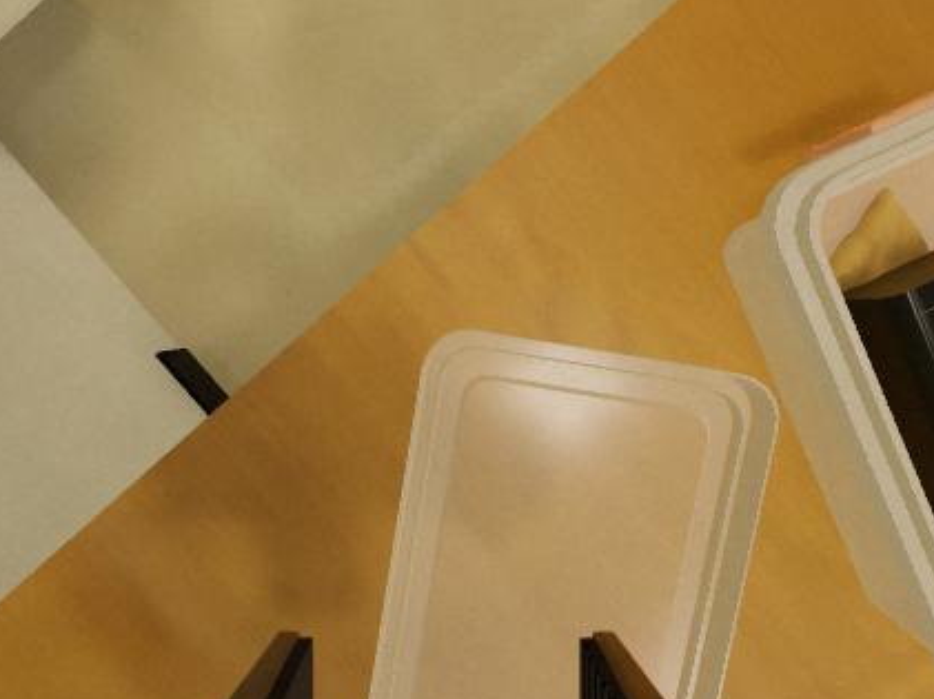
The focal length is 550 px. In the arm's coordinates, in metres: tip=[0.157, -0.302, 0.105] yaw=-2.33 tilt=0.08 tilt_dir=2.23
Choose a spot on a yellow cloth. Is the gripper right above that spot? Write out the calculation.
Yellow cloth: pixel (879, 223)
Spot straight below the gripper: (448, 543)
Offset right in the picture ≈ 0.129 m
Offset up in the picture ≈ 0.101 m
Picture right, in the arm's axes = (cos(yaw), sin(yaw)) = (cos(-2.33), sin(-2.33)) = (-0.688, -0.725)
Picture up, in the arm's axes = (-sin(yaw), cos(yaw)) = (0.725, -0.688)
Move = offset right × picture right + offset up × picture up = 0.129 × (-0.688, -0.725) + 0.101 × (0.725, -0.688) = (-0.016, -0.163) m
Target = tip + move = (0.157, -0.302) + (-0.016, -0.163) = (0.141, -0.465) m
Length of the move = √((-0.016)² + (-0.163)²) = 0.164 m
Lined up (within 0.02 m)? 0.164 ≥ 0.02, so no
